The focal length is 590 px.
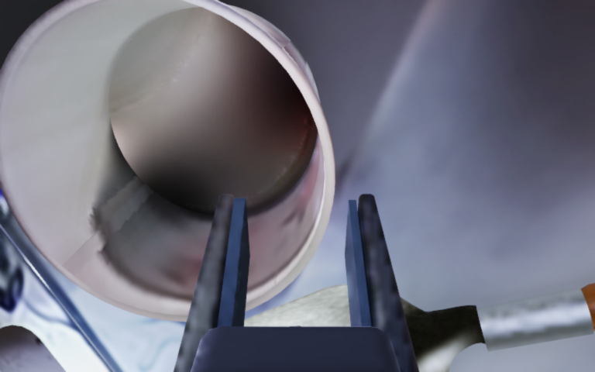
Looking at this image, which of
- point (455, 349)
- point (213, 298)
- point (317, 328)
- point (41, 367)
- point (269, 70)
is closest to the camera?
point (317, 328)

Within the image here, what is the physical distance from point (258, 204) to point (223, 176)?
1.9cm

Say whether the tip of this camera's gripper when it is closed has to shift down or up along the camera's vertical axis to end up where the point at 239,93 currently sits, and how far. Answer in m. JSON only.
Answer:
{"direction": "up", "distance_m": 0.048}

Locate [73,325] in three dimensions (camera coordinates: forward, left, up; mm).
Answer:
(302, 115, -72)

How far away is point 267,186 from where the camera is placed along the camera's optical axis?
0.251 meters

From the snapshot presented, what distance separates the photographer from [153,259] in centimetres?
23.1

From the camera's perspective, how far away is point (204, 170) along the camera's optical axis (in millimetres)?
252

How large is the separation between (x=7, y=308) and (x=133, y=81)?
0.148 m

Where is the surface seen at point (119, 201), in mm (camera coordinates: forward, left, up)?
(243, 73, -7)

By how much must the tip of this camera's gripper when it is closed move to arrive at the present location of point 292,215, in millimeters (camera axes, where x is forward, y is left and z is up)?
(68, 2, 0)

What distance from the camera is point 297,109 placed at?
236 millimetres

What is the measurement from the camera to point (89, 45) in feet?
0.692

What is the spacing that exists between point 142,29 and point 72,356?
0.180 metres

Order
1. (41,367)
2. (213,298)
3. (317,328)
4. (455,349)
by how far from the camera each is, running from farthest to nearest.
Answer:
1. (41,367)
2. (455,349)
3. (213,298)
4. (317,328)

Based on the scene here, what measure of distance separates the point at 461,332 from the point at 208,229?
0.398 feet

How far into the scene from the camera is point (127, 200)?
247 mm

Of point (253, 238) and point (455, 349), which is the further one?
point (455, 349)

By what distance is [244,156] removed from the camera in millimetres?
247

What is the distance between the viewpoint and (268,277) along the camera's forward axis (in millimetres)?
206

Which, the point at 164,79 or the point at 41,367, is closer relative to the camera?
the point at 164,79

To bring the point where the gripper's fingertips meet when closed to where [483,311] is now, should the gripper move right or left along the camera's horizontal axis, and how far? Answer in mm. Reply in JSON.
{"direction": "right", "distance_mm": 79}

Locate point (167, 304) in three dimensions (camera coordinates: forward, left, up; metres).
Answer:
(0.213, 0.047, -0.043)

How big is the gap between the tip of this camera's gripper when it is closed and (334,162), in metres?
0.029

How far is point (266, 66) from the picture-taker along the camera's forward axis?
23.1cm

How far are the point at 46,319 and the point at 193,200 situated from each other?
114 millimetres

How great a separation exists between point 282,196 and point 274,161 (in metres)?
0.016
